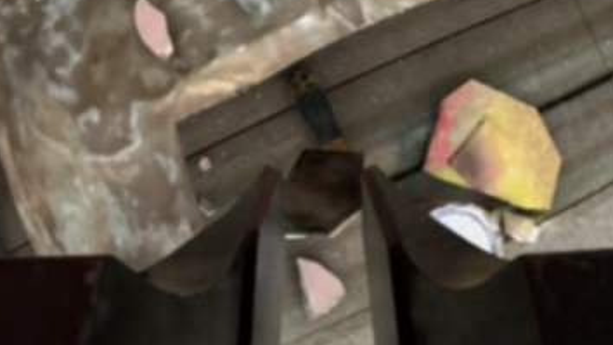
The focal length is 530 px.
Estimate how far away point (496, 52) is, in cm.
44.3
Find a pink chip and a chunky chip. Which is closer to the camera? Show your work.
Pink chip: pixel (324, 299), depth ≈ 44.1 cm
Chunky chip: pixel (335, 191), depth ≈ 14.7 cm
Comparison: 14.7 < 44.1
Closer to the camera: chunky chip
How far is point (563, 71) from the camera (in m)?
0.444
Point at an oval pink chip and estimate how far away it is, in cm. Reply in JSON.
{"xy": [148, 30], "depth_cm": 21.8}
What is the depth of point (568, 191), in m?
0.450
